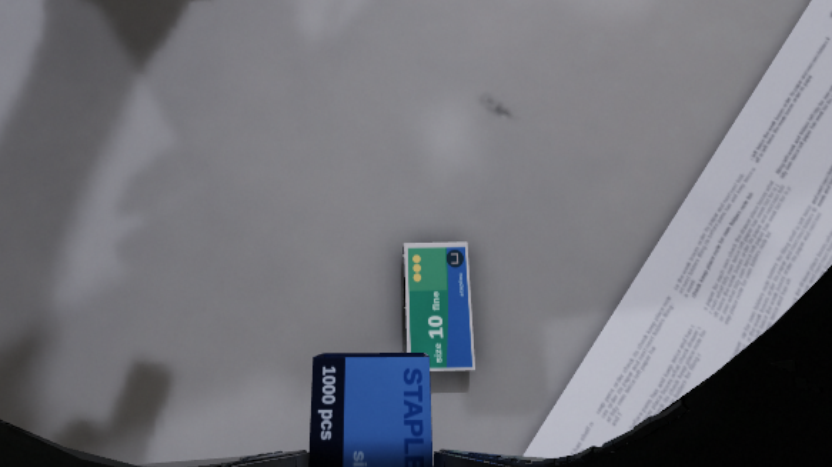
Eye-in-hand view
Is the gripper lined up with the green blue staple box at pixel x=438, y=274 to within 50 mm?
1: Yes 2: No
1
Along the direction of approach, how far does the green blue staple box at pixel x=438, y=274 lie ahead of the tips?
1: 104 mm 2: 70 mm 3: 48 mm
2
